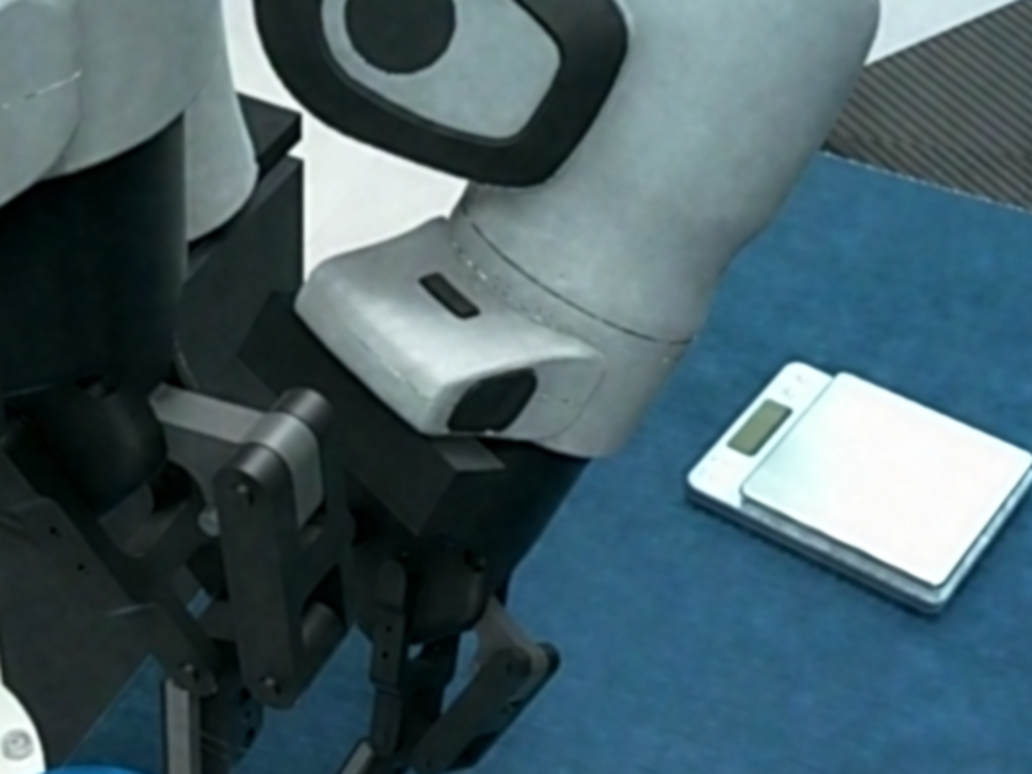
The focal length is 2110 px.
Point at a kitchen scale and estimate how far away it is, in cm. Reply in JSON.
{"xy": [826, 479], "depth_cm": 92.0}
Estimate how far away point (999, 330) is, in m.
1.022
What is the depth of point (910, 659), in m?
0.871
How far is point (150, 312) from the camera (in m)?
0.363
